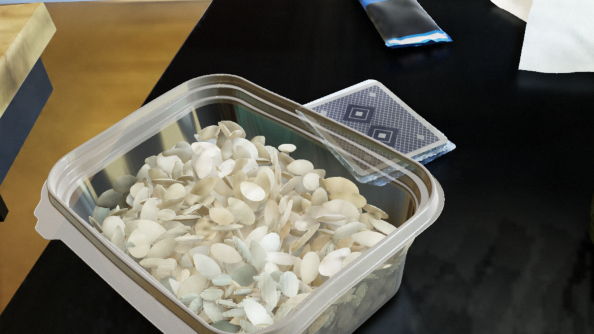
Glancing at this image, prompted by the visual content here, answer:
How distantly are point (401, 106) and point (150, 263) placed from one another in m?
0.210

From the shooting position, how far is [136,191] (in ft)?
1.288

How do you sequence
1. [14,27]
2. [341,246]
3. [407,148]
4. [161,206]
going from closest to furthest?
[341,246] → [161,206] → [407,148] → [14,27]

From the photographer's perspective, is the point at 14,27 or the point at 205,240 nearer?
the point at 205,240

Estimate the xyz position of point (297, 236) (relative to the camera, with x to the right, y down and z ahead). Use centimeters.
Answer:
(0.0, 3.6, 36.7)

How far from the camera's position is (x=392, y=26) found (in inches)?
22.48

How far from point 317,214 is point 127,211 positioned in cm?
11.0

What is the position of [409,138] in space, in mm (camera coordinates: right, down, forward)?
(70, -18, 449)

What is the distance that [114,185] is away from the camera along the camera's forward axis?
1.290ft

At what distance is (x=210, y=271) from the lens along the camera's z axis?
0.354 m

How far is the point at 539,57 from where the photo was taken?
519 mm

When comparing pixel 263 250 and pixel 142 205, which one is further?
pixel 142 205

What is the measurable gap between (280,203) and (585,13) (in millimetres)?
332

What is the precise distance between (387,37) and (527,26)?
0.108m

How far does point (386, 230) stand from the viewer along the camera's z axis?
0.353 m

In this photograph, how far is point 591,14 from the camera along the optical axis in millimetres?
555

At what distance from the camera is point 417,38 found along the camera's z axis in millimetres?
558

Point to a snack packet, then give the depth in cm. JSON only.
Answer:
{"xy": [398, 31], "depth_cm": 56.5}
